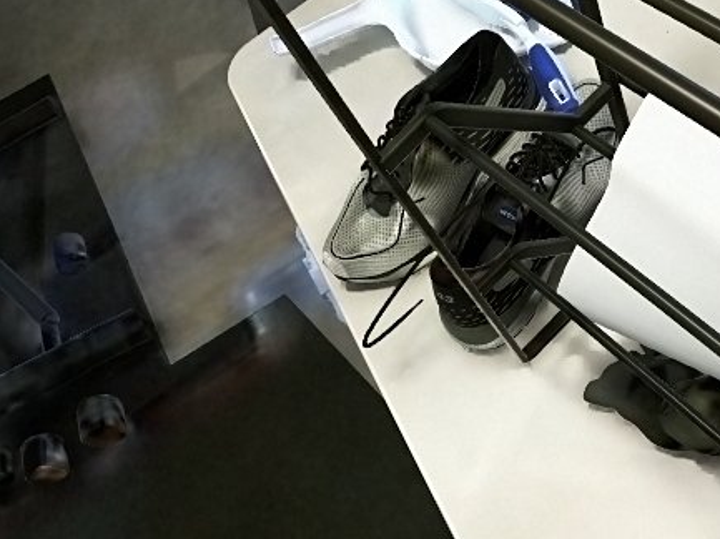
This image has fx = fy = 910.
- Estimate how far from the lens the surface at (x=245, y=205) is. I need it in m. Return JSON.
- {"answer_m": 2.22}
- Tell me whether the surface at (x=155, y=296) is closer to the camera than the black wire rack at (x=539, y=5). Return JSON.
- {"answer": false}
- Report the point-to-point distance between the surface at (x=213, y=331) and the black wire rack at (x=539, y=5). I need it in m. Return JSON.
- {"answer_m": 1.87}
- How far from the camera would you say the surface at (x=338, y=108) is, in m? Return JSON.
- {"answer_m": 0.50}
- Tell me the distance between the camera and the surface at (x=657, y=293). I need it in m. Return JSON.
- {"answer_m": 0.44}
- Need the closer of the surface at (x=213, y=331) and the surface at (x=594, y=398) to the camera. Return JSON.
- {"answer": "surface at (x=594, y=398)"}
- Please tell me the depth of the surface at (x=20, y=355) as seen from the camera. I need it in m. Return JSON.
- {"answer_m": 2.30}
